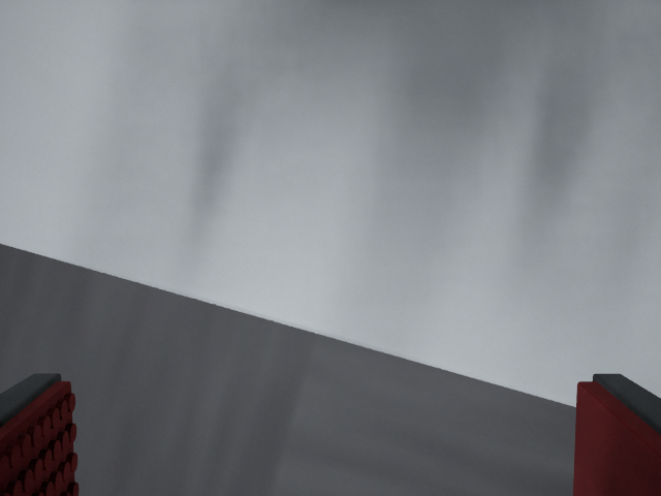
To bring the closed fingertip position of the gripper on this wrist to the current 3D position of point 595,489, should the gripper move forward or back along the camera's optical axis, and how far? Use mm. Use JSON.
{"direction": "back", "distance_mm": 24}

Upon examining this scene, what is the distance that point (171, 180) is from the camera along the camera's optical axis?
8.86 inches

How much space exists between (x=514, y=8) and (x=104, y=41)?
11.5 cm

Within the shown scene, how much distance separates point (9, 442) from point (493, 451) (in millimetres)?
944

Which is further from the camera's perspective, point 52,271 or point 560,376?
point 52,271

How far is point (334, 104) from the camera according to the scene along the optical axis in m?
0.222

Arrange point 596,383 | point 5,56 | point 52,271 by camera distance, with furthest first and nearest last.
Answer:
point 52,271
point 5,56
point 596,383

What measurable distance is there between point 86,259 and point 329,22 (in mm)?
97

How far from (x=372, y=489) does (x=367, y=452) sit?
4.9cm

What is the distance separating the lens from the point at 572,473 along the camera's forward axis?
99.1 centimetres

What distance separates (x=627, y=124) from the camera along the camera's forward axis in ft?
0.730

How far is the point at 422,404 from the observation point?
982 millimetres

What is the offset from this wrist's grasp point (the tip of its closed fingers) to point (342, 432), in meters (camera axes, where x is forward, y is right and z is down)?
(0.841, 0.016, 0.200)

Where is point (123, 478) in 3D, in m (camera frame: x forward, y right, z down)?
(0.995, -0.262, 0.292)

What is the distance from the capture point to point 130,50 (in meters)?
0.221

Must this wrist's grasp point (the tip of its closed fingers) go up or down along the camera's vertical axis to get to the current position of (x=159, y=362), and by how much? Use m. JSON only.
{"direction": "down", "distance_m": 0.111}

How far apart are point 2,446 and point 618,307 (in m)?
0.178

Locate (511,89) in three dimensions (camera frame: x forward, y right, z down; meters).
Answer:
(0.222, 0.051, -0.045)

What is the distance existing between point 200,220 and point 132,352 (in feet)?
2.592

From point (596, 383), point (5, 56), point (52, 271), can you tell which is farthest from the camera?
point (52, 271)

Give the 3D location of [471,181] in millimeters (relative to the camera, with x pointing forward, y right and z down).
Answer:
(225, 40, -19)

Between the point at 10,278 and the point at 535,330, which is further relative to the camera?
the point at 10,278

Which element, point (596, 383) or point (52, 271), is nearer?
point (596, 383)

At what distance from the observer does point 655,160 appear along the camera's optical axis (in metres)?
0.224

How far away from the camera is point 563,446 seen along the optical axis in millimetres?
987

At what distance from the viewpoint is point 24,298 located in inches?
38.14

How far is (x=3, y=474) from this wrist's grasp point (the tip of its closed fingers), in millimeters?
61
